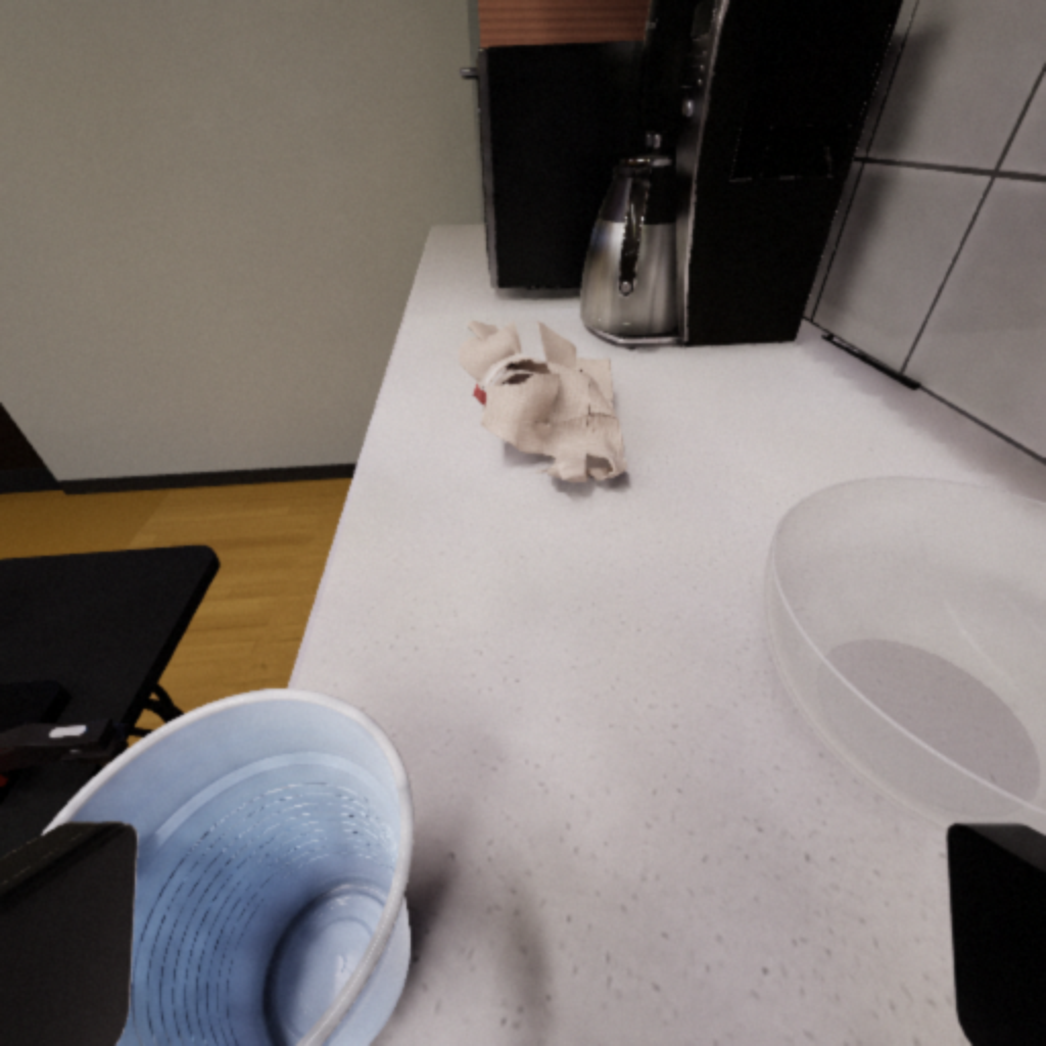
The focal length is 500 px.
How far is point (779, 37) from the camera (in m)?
0.496
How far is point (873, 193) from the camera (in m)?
0.628
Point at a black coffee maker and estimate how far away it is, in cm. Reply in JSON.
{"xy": [777, 125], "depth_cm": 54.0}
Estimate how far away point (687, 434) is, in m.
0.511
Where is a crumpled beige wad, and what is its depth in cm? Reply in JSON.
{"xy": [534, 417], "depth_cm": 44.4}
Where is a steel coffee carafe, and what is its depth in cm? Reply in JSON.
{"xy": [644, 264], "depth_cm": 65.0}
